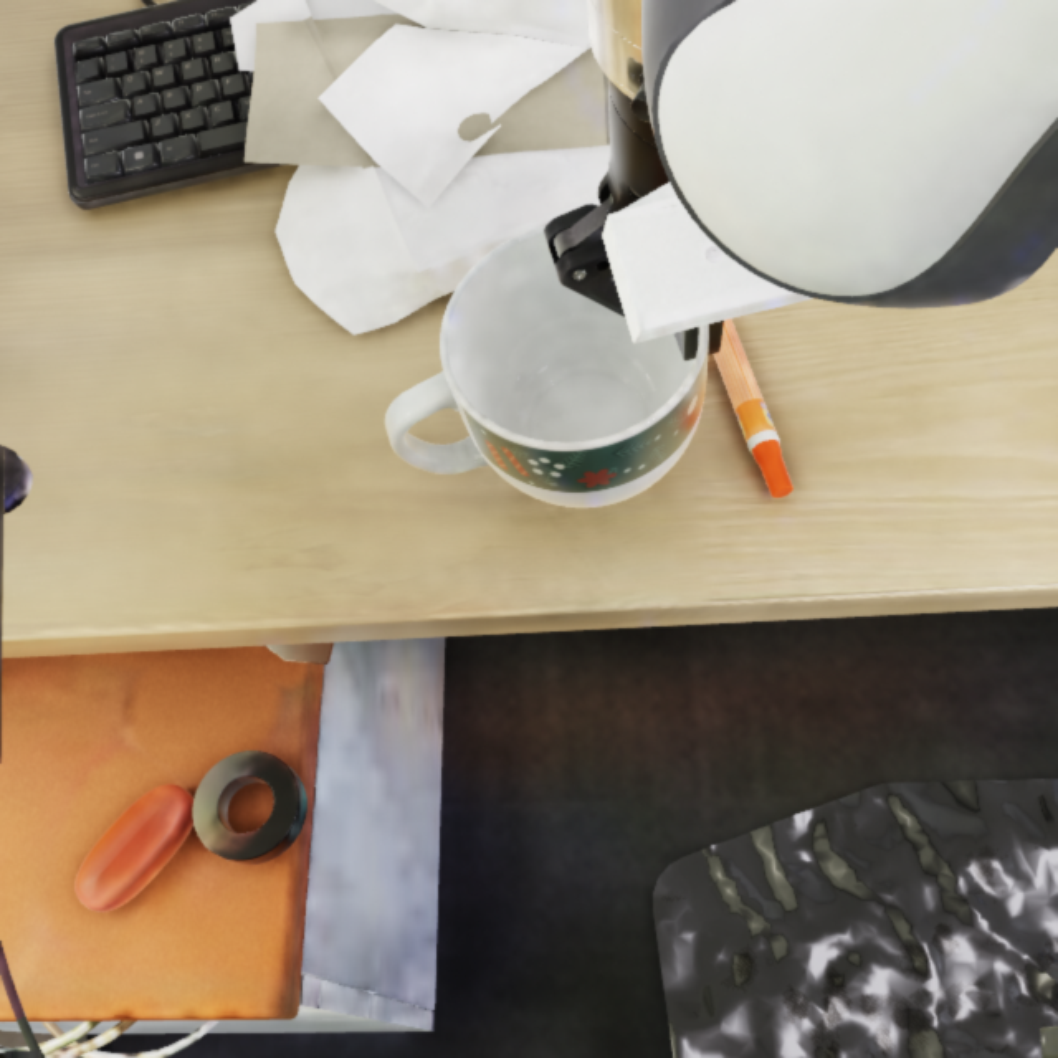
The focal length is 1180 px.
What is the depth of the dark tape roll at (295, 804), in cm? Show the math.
Real span ≈ 6.6 cm
Edge pixels: (208, 849), (290, 767)
Apparent span = sqrt((290 - 208)^2 + (849 - 767)^2) = 116 px
Distance = focal length * real span / apparent span = 1180 * 6.6 / 116 = 67.1 cm
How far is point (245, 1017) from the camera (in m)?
0.678
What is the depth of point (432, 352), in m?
0.667
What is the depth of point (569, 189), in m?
0.659
